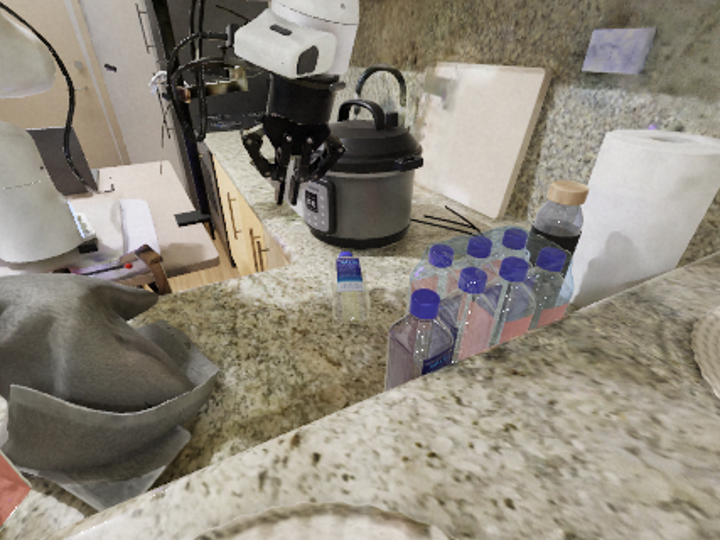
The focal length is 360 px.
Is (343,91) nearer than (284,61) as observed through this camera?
No

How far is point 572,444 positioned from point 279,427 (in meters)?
0.313

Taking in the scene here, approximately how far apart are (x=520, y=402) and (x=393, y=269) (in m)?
0.448

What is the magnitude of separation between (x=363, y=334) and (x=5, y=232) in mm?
693

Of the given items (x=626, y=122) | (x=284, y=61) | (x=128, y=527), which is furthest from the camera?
(x=626, y=122)

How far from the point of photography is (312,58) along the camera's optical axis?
0.339m

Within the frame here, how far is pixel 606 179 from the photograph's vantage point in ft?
1.891

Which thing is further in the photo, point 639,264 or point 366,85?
point 366,85

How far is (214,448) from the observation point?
0.422m

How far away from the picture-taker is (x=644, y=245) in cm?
56.8

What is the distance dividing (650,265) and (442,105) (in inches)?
29.12

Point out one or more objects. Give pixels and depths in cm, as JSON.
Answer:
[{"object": "black domed lid", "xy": [365, 139], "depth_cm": 71.6}, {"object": "grey towel", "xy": [134, 402], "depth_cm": 39.2}, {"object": "cutting board", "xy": [461, 134], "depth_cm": 105.0}]

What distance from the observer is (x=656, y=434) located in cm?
32.3

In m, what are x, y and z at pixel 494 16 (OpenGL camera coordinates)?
(0.336, 0.637, -0.926)

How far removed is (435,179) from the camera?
3.812ft

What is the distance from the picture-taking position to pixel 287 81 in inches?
14.81

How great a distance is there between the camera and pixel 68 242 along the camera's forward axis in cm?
72.4

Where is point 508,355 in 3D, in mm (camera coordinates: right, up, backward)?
(159, -92, -400)
